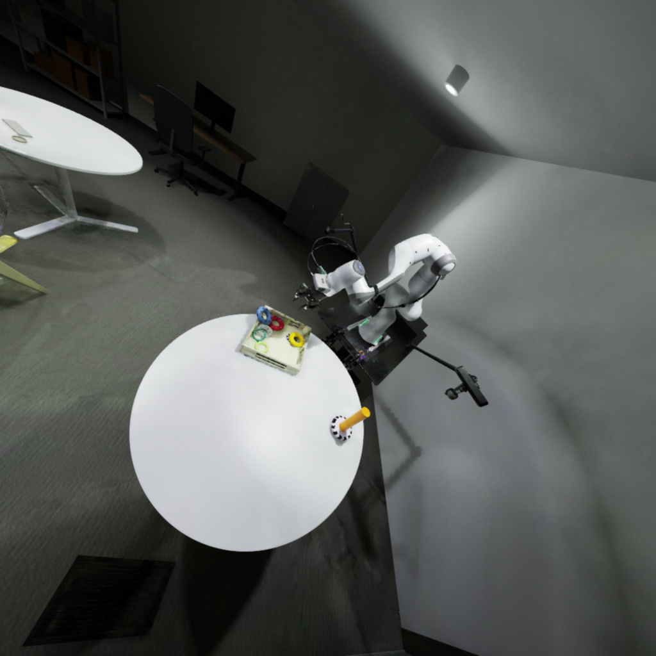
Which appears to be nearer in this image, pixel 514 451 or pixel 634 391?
pixel 634 391

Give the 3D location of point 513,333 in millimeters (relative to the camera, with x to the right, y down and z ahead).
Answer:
(1388, 41, 1575)

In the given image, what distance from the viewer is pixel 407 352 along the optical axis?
1.688 metres

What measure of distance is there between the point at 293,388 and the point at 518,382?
1.530m

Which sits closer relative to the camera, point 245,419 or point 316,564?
point 245,419

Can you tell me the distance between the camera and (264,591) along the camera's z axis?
1235mm

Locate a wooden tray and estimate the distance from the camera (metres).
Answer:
(280, 352), 1.032 metres

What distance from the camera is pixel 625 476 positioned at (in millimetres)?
946

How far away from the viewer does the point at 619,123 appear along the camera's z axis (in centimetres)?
109.1

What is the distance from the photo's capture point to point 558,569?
0.999 metres

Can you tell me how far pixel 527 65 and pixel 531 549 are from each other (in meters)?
2.632

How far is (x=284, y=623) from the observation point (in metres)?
1.201

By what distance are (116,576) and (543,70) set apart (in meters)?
3.409

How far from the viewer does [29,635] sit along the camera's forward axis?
847 millimetres

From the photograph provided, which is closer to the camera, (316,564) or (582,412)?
(582,412)

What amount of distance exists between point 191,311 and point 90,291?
722mm

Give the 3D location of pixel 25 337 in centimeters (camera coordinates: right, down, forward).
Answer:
(-198.2, 6.1, 138.1)

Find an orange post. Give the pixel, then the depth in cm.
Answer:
(344,429), 90.2 cm

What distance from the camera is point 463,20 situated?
1227 mm
